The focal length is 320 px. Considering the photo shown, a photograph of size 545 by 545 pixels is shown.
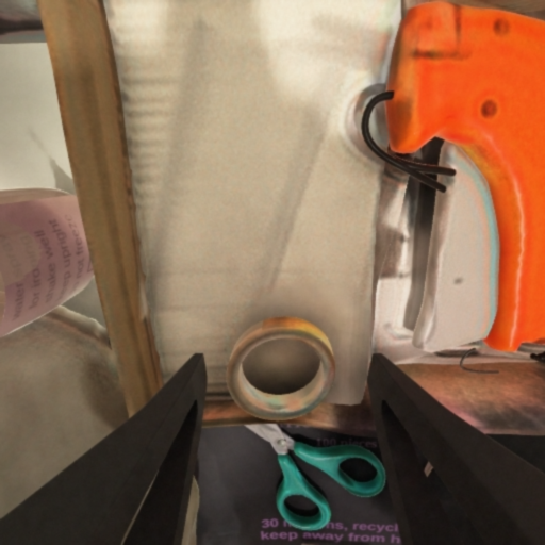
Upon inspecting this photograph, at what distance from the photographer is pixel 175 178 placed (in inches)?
4.56

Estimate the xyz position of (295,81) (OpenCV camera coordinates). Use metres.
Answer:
(0.007, -0.062, 0.104)

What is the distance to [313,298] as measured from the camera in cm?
12.5

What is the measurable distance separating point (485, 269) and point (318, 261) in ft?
0.22

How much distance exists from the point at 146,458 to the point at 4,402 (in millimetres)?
112

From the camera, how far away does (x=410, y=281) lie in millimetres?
144

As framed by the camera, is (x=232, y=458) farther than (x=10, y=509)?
Yes

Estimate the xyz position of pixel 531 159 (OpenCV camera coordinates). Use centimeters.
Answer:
(8.6, -3.7, 10.6)

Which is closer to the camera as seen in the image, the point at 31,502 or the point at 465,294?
the point at 31,502

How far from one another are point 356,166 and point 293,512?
23.4 cm

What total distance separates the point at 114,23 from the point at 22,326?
0.438ft

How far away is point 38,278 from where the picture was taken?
0.14 meters

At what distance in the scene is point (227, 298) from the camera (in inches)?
5.04

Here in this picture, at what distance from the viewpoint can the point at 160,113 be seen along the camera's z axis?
0.362 feet

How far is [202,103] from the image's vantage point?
10.9 centimetres

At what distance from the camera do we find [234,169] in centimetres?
11.4

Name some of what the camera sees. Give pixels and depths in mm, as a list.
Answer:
- scissors (271, 434): 199 mm
- brown cardboard box (103, 175): 102 mm
- tape roll (268, 411): 122 mm

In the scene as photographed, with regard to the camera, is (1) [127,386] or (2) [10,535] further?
(1) [127,386]
